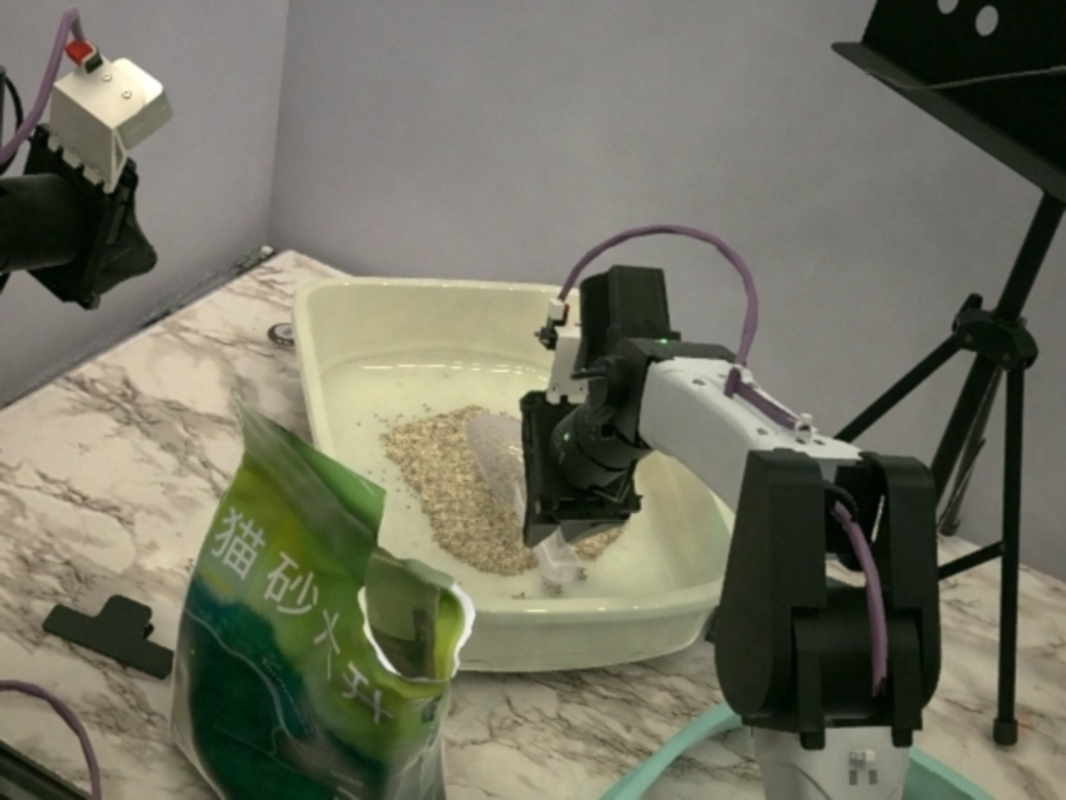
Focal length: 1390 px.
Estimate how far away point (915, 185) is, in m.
1.228
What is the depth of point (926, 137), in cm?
120.6
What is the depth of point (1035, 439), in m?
1.275
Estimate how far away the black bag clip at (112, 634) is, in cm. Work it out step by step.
True size ~ 4.7 cm
Edges: (103, 656), (128, 597)
Size in pixels = sqrt((128 - 103)**2 + (656 - 597)**2) = 64 px
Distance = focal length * true size / size in pixels = 1390 * 4.7 / 64 = 102.1 cm
